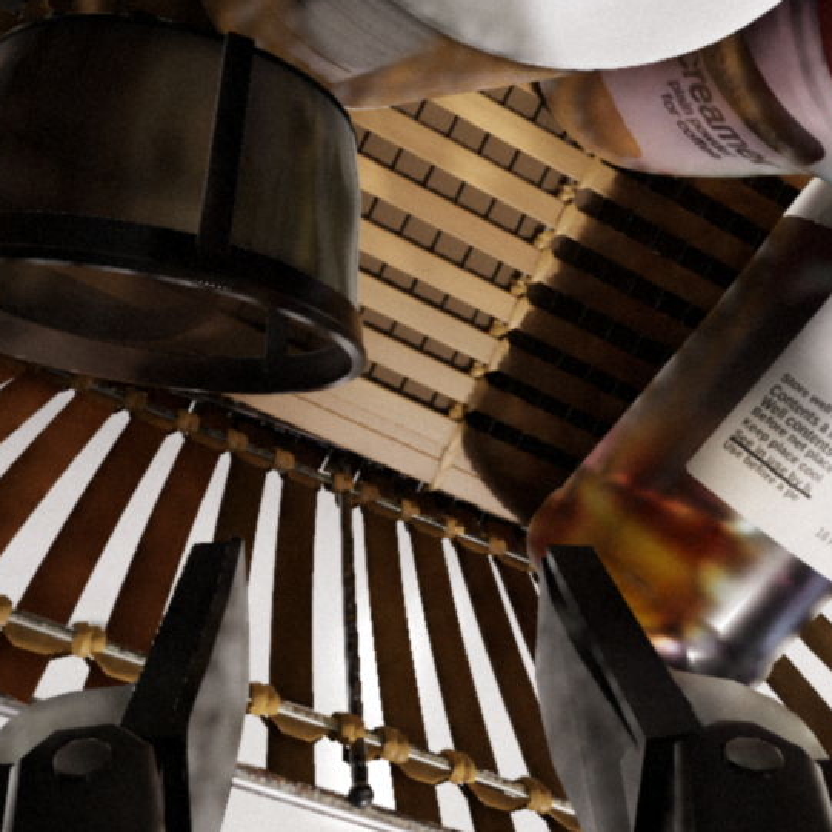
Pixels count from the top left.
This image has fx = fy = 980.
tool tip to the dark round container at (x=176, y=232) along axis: 4cm
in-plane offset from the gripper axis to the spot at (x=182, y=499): left 4cm / down 3cm
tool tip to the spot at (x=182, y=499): 11cm
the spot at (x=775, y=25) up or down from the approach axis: up
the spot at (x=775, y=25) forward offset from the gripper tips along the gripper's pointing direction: 5cm
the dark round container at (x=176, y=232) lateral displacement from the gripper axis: left 3cm
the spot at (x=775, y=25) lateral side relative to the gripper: right
